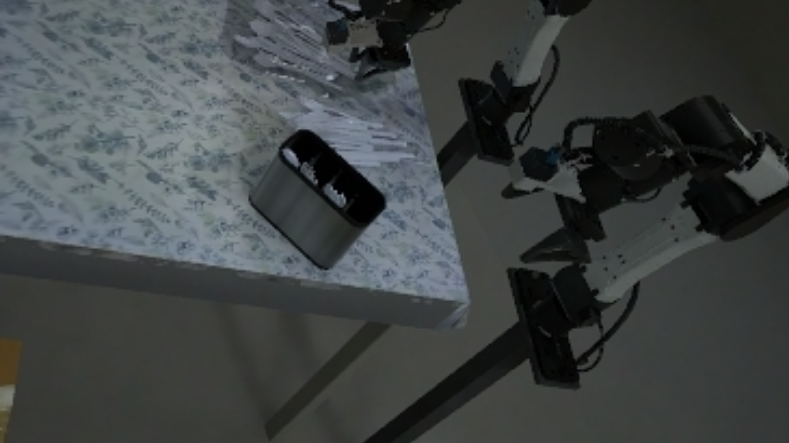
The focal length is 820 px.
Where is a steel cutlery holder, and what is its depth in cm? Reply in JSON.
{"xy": [325, 232], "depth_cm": 123.0}
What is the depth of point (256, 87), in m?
1.478
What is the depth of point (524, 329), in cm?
136.4
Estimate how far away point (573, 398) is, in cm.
229.4
